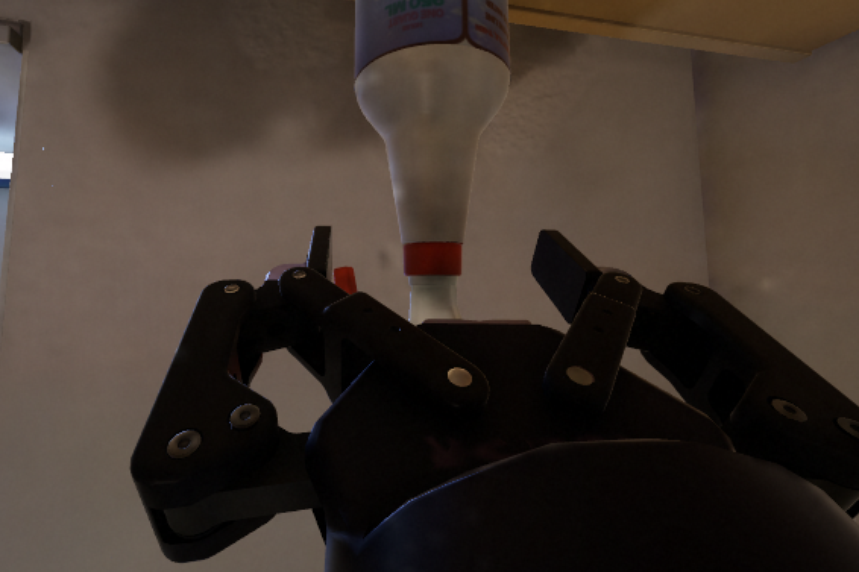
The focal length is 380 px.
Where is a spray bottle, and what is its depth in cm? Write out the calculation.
Position in the image: (445, 2)
Opposite edges: (355, 61), (509, 61)
Apparent size = 509 - 355 = 154 px
Physical size: about 7.8 cm
Depth = focal length * physical size / apparent size = 380 * 7.8 / 154 = 19.2 cm
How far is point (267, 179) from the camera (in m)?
0.394
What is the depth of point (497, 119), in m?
0.460
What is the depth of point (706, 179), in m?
0.514
